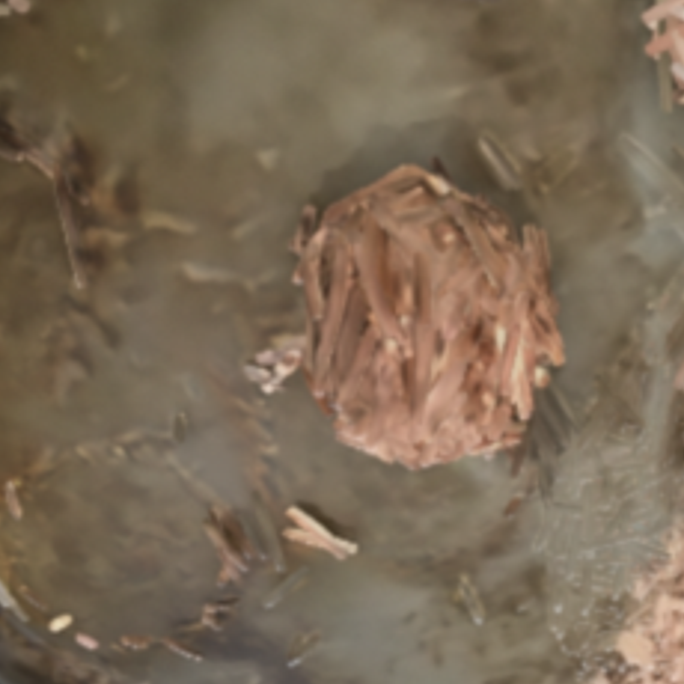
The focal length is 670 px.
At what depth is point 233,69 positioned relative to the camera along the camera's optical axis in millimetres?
149

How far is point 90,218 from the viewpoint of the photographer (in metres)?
0.16

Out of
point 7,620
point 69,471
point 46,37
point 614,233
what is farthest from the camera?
point 7,620

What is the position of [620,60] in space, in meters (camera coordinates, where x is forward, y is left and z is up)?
(0.148, -0.069, 0.072)

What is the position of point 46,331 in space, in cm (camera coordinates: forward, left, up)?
(17.4, 8.2, 0.5)

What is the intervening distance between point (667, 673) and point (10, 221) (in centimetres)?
29.9

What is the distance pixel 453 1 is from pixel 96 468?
0.539 feet

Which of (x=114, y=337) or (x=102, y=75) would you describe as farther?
(x=114, y=337)

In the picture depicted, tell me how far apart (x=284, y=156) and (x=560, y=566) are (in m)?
0.16

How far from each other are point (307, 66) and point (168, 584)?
0.17 metres

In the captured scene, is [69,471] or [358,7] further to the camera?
[69,471]

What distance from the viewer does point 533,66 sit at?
14.9 centimetres

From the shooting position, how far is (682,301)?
172 mm

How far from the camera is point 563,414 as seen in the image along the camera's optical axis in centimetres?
19.0

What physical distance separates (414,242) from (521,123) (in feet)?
0.15

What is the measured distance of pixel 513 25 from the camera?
145 millimetres

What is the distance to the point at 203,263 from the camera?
168mm

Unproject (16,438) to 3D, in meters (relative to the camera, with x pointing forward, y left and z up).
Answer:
(0.188, 0.101, -0.028)

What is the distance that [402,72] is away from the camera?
0.15 meters

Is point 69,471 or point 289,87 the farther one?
point 69,471

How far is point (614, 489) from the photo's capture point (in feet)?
0.64

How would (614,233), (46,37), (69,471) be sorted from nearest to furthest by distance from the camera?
(46,37) < (614,233) < (69,471)

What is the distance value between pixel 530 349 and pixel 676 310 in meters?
0.06
